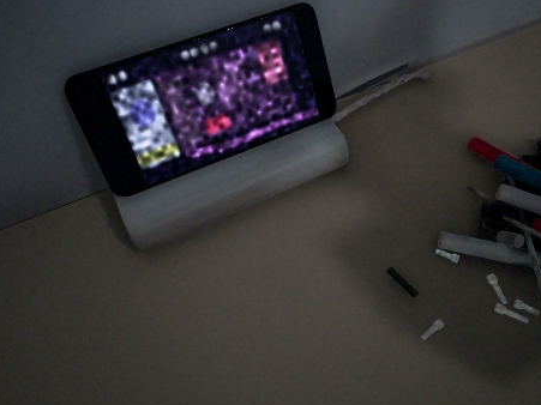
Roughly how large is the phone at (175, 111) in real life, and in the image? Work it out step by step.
True size ≈ 15.3 cm
Edge pixels: (86, 140), (327, 63)
Apparent size = √((327 - 86)² + (140 - 63)²) = 253 px
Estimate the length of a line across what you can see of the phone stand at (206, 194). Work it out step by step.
True size ≈ 14.7 cm
Edge pixels: (123, 223), (347, 147)
Apparent size = √((347 - 123)² + (223 - 147)²) = 237 px
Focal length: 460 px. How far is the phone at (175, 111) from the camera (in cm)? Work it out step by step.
Depth = focal length × true size / apparent size = 460 × 15.3 / 253 = 27.8 cm
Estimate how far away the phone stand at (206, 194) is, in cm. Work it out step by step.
Depth = focal length × true size / apparent size = 460 × 14.7 / 237 = 28.5 cm
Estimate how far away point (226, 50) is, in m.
0.270
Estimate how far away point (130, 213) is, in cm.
27.1
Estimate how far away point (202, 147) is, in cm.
28.2
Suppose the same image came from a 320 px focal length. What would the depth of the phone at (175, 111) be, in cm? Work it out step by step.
Depth = focal length × true size / apparent size = 320 × 15.3 / 253 = 19.4 cm
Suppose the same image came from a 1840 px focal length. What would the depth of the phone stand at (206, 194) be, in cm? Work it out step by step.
Depth = focal length × true size / apparent size = 1840 × 14.7 / 237 = 114.1 cm
